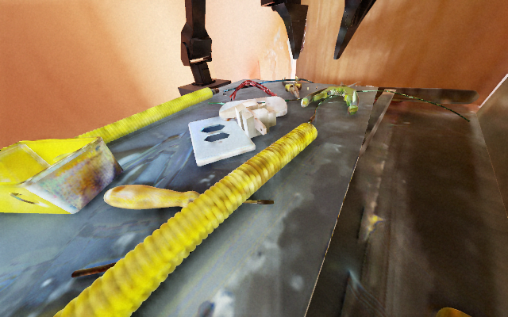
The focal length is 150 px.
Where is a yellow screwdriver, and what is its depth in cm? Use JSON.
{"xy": [125, 196], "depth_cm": 12.5}
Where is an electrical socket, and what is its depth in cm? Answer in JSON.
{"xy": [250, 119], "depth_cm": 19.6}
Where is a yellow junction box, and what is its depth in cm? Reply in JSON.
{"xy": [28, 189], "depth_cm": 11.4}
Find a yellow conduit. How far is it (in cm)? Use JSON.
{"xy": [113, 288], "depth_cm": 6.8}
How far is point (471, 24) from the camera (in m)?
0.361
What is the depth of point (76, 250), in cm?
11.4
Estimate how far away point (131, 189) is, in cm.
12.9
